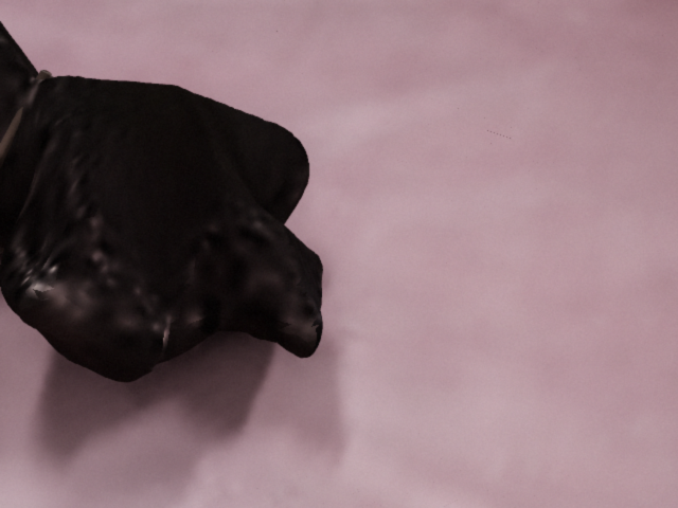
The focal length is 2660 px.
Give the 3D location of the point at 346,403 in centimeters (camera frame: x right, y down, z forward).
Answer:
(0.2, 3.3, 57.8)

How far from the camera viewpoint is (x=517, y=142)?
24.66 inches

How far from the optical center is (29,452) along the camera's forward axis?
22.39 inches

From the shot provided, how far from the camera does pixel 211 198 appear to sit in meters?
0.558

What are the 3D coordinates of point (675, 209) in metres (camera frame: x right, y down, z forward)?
(0.078, -0.010, 0.614)

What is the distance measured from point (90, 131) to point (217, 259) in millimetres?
38

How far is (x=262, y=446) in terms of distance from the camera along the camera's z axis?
0.570 meters

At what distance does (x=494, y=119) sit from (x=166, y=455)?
12.3cm

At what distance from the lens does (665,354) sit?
587 millimetres

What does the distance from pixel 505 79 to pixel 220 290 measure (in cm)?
11.5

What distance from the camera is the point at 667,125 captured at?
2.067ft

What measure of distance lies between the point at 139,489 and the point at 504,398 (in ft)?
0.269

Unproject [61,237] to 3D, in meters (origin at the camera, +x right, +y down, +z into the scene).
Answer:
(-0.056, -0.003, 0.541)

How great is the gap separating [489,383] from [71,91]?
0.111 m

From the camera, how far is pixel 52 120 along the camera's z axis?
0.571 m

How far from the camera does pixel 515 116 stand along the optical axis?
24.86 inches

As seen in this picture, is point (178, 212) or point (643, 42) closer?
point (178, 212)

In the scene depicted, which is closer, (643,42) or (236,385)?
(236,385)

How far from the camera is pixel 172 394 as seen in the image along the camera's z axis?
0.579m

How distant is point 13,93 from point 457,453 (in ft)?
0.412

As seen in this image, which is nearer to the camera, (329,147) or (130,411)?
(130,411)
